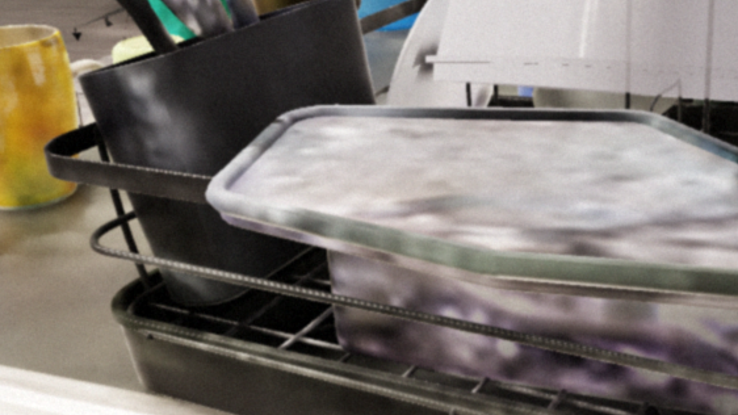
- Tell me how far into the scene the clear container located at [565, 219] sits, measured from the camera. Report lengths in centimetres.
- approximately 27 centimetres
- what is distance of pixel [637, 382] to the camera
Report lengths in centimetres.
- approximately 34 centimetres
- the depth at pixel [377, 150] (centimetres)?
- approximately 34 centimetres
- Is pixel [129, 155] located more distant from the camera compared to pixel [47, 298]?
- no
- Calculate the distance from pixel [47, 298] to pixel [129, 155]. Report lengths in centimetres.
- approximately 17 centimetres
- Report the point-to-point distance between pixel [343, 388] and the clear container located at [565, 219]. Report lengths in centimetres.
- approximately 14 centimetres
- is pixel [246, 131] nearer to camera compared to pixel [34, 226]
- yes
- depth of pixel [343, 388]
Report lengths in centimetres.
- approximately 37 centimetres
